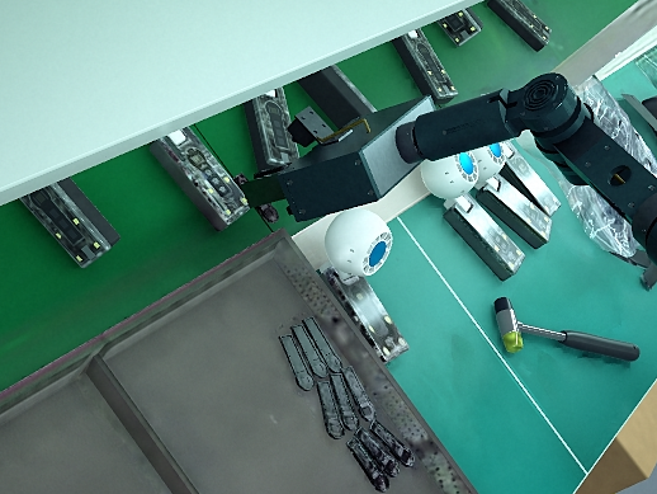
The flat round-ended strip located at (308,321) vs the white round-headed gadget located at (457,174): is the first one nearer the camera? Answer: yes
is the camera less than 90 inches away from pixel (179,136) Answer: yes
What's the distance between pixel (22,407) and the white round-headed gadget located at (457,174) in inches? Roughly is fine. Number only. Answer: 24
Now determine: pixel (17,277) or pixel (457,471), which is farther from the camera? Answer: pixel (457,471)
